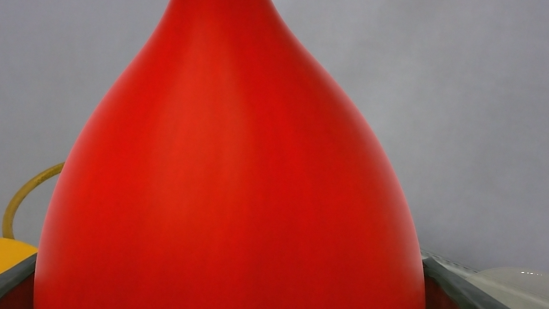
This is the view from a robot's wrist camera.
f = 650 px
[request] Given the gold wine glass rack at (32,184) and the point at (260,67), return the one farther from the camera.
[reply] The farther one is the gold wine glass rack at (32,184).
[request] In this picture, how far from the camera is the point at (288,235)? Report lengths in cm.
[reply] The camera is 9.2 cm from the point at (288,235).
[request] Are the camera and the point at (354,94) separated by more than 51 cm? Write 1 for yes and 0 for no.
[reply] 1
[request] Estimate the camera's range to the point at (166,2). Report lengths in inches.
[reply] It's roughly 23.1 in from the lens.
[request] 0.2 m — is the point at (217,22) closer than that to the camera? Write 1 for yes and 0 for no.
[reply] 1
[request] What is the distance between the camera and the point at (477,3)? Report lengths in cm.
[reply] Roughly 58.5 cm from the viewpoint.
